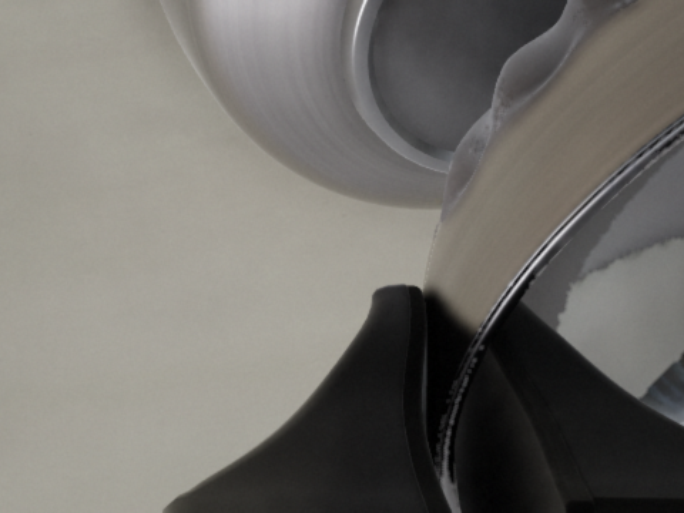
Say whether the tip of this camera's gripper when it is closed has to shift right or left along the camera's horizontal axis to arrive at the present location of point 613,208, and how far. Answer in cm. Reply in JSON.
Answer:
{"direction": "right", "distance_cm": 3.7}

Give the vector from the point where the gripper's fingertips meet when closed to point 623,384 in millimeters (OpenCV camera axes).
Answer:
(43, 13, 50)

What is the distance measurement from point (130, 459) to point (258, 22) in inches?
8.69

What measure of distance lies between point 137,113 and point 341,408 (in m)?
0.180

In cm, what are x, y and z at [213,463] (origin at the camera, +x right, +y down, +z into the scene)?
(-4.9, 8.0, 37.4)

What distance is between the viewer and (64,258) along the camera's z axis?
0.291m

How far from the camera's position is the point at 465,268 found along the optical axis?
0.117 metres

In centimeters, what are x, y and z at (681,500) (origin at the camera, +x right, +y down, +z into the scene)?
(2.5, 1.8, 7.1)

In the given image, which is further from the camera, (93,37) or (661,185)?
(93,37)

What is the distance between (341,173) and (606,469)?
5.72 inches

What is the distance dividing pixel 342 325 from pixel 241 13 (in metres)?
0.162

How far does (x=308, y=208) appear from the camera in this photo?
295 millimetres

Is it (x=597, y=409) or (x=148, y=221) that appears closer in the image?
(x=597, y=409)

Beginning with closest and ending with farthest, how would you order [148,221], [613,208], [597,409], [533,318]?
1. [597,409]
2. [533,318]
3. [613,208]
4. [148,221]

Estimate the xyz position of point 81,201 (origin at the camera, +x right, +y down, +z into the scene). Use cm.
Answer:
(-7.4, -1.6, 27.8)

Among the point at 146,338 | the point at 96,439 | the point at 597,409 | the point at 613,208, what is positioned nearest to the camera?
the point at 597,409

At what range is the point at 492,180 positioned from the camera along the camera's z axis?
0.117 metres

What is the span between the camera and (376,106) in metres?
0.192

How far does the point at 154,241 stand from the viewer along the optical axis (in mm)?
293

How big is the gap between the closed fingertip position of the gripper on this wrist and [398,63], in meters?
0.066

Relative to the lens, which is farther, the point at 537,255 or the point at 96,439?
the point at 96,439

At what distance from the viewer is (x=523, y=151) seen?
0.112m

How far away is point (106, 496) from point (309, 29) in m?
0.248

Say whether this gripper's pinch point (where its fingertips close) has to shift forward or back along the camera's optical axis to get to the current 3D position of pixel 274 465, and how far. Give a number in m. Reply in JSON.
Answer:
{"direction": "back", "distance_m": 0.060}

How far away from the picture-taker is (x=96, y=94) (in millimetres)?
256

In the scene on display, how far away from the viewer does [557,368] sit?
0.106m

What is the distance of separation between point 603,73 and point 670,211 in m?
0.089
